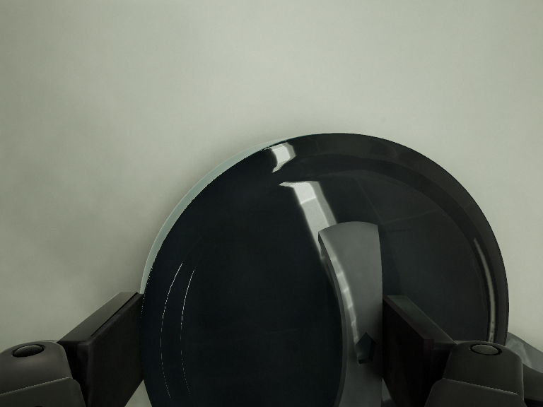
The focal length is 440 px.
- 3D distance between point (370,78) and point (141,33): 8 cm
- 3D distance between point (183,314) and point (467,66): 14 cm
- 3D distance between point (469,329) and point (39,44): 16 cm
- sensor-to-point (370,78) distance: 17 cm
